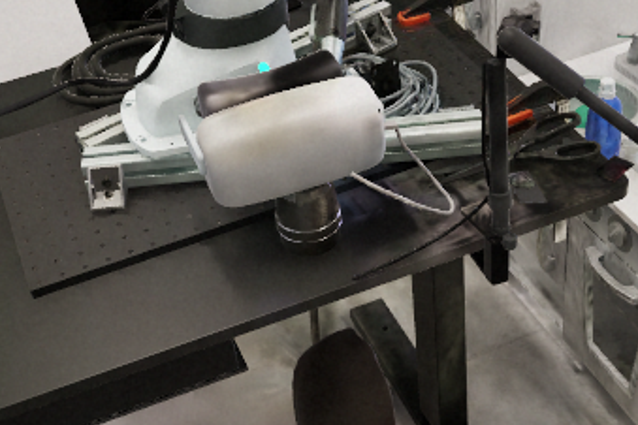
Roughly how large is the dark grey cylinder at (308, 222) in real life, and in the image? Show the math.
True size: about 6.7 cm
Edge pixels: (278, 232), (340, 213)
Apparent size = sqrt((340 - 278)^2 + (232 - 213)^2) = 65 px
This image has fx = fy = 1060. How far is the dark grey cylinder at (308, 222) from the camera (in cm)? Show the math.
Depth = focal length * true size / apparent size = 1060 * 6.7 / 65 = 109.3 cm
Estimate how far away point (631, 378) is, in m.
1.625
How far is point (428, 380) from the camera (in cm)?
168.5
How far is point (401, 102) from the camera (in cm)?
126.0
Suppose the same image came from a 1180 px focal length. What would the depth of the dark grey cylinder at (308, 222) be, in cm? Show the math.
Depth = focal length * true size / apparent size = 1180 * 6.7 / 65 = 121.6 cm
